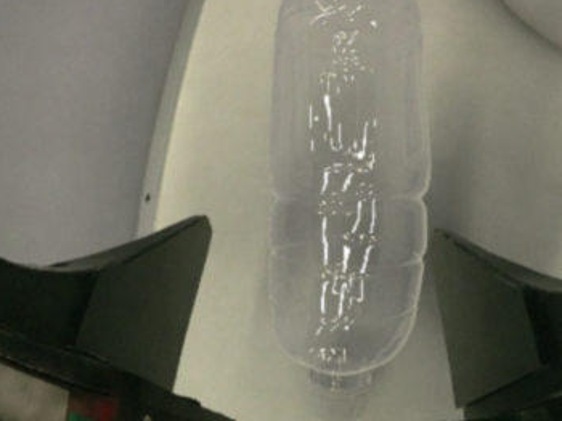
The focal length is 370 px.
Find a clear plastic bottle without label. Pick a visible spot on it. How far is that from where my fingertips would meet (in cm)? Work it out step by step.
Where the fingertips would meet: pixel (318, 220), depth ≈ 14.5 cm
Clear plastic bottle without label: pixel (341, 102), depth ≈ 12.8 cm
Forward = object depth − fingertip depth = 12.8 − 14.5 = -1.7 cm
Right of the fingertips ≈ 0.8 cm
Down from the fingertips ≈ -4.3 cm
Straight-line distance = √(forward² + right² + down²) = √((-1.7)² + 0.8² + (-4.3)²) = 4.7 cm
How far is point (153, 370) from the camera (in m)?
0.099
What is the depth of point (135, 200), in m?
0.271
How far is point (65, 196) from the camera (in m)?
0.205
